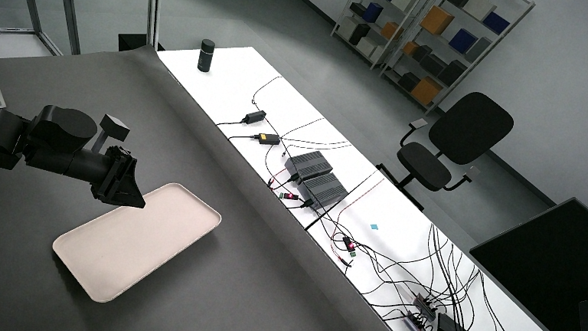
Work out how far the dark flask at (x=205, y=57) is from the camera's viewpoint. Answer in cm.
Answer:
144.9
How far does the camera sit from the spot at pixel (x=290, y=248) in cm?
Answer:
102.3
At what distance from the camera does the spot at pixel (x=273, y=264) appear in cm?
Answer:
95.5
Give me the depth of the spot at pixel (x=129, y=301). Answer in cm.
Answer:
72.5
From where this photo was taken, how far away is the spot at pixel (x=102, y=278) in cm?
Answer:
68.0
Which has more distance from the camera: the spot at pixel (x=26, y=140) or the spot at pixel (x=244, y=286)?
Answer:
spot at pixel (x=244, y=286)
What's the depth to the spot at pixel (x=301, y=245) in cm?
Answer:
104.9
